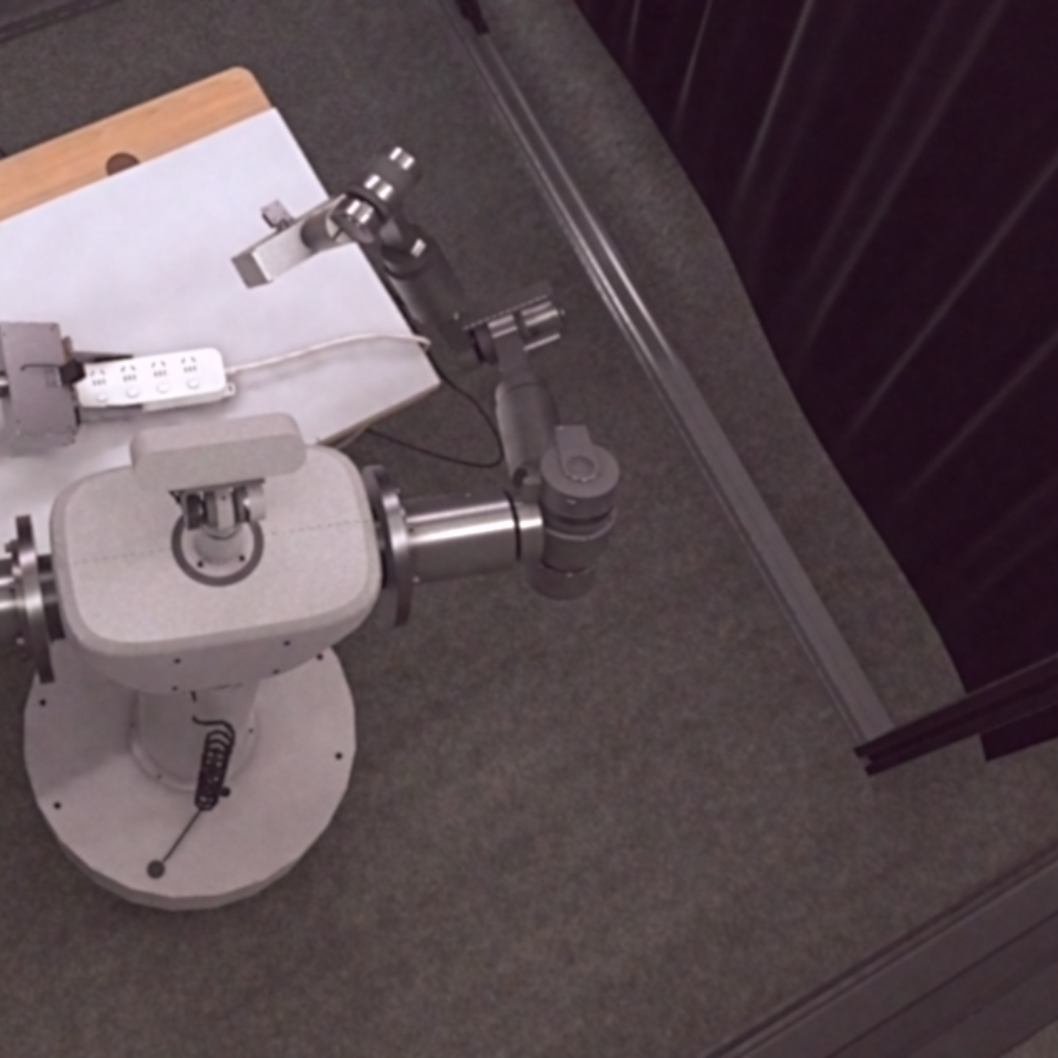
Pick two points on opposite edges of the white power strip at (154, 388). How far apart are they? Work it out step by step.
Physical size ≈ 7.3 cm
Endpoints: (149, 356), (157, 408)
Apparent size = √((157 − 149)² + (408 − 356)²) = 53 px
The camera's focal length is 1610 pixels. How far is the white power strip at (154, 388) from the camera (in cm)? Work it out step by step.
Distance from the camera = focal length × physical size / apparent size = 1610 × 7.3 / 53 = 221.8 cm
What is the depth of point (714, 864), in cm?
283.4
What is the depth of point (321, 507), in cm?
162.2
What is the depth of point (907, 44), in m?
2.36
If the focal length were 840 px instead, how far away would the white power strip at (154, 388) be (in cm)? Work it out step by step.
Distance from the camera = focal length × physical size / apparent size = 840 × 7.3 / 53 = 115.7 cm
